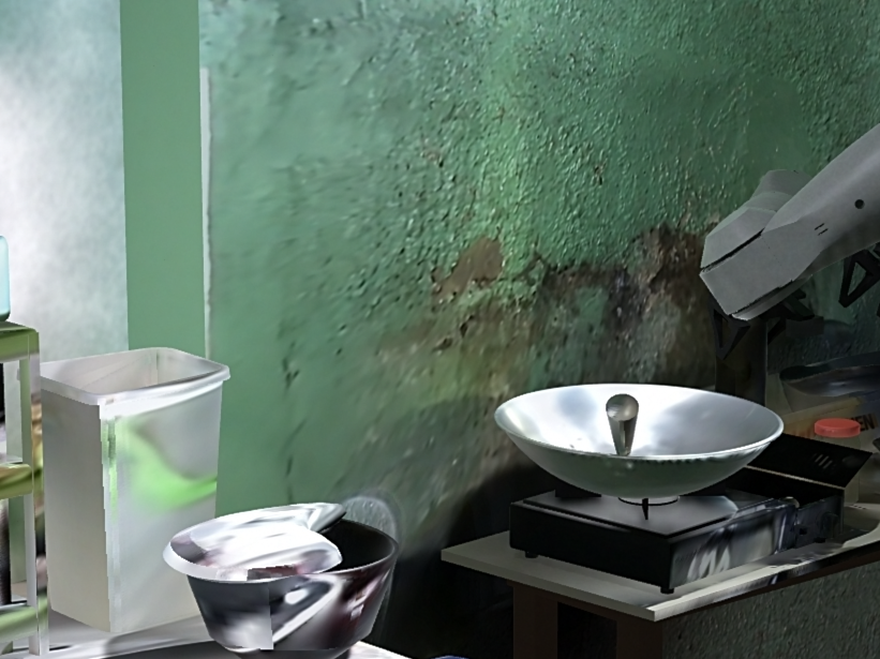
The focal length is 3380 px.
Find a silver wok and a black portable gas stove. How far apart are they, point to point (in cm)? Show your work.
Silver wok: pixel (590, 436), depth ~ 405.0 cm
Black portable gas stove: pixel (740, 526), depth ~ 388.2 cm
Offset in the image plane ~ 19.9 cm
Depth offset = 405.0 - 388.2 = 16.8 cm
Total distance = sqrt(offset in the image plane**2 + depth offset**2) = sqrt(19.9**2 + 16.8**2) = 26.0 cm
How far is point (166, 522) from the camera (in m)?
3.674
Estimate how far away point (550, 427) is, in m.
4.030
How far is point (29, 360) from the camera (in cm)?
350.3
